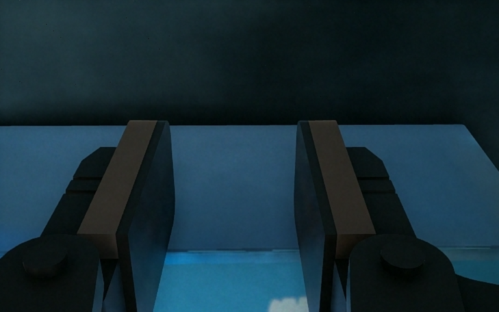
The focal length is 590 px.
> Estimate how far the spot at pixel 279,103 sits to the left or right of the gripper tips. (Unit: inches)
right by 0.4
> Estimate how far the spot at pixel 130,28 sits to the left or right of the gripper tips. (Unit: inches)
left by 1.0
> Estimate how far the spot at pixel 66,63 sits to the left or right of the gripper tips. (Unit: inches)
left by 1.7
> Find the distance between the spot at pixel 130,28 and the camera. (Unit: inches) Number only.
5.7
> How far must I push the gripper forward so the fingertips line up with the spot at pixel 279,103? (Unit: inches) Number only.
1.9
